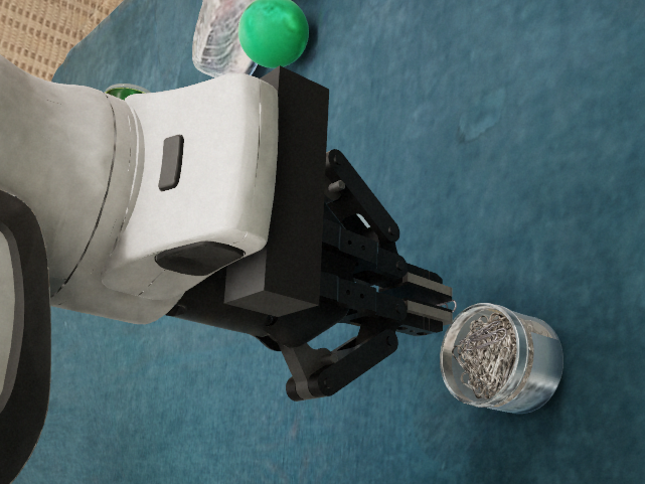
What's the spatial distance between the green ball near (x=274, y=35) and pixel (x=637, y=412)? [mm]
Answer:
450
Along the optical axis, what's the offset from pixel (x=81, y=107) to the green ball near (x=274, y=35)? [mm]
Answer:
421
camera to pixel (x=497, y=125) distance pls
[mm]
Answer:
556
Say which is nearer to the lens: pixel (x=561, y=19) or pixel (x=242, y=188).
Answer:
pixel (x=242, y=188)
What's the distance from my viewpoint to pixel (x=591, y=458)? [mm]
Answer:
442
